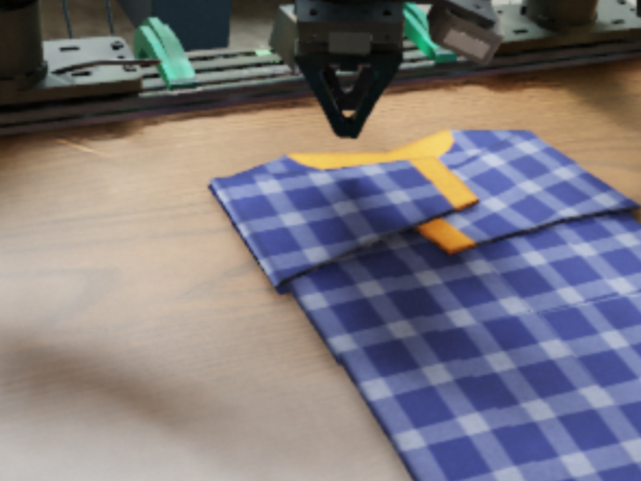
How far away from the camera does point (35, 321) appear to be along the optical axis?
57.2 cm

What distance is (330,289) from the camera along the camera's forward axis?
2.031ft

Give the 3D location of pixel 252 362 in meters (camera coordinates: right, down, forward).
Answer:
(-0.039, 0.070, 0.566)

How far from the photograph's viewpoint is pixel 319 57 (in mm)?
619

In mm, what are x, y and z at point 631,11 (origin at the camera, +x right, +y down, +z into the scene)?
(297, -218, 954)

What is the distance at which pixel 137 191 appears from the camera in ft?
2.25

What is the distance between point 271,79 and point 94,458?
0.39 metres

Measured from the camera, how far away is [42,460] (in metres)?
0.49

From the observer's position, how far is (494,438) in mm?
535

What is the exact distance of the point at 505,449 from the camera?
0.53 metres

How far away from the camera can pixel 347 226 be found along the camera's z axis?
2.184 feet

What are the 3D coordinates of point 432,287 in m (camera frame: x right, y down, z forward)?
(0.071, 0.030, 0.633)

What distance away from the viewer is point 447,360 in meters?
0.58

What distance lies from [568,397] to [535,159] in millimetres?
252

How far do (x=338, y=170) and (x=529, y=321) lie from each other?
18.6 cm

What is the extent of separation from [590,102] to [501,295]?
310 millimetres
